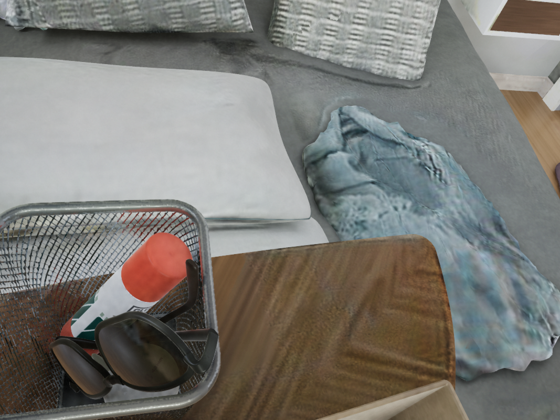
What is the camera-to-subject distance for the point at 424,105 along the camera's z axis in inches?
50.95

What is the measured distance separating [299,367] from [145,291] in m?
0.128

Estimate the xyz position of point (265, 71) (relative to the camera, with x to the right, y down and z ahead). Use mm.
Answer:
(-35, -343, 1192)

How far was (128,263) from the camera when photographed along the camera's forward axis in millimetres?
241

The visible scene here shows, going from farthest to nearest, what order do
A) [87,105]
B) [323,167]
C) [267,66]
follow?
1. [267,66]
2. [323,167]
3. [87,105]

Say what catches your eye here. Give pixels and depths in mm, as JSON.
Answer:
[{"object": "sunglasses", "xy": [124, 353], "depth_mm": 203}]

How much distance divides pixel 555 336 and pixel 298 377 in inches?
31.16

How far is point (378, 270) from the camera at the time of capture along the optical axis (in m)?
0.371

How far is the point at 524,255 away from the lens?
1.011m

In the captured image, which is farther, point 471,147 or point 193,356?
point 471,147

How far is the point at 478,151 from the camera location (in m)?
1.232

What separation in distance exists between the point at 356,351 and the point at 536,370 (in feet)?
2.368

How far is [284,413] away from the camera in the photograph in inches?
11.72

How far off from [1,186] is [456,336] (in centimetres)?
76.2

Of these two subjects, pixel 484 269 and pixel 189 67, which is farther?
pixel 189 67

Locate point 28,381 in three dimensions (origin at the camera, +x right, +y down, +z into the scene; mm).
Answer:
(-150, 102, 284)

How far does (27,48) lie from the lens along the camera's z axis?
3.601 ft

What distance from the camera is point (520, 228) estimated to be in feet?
3.614
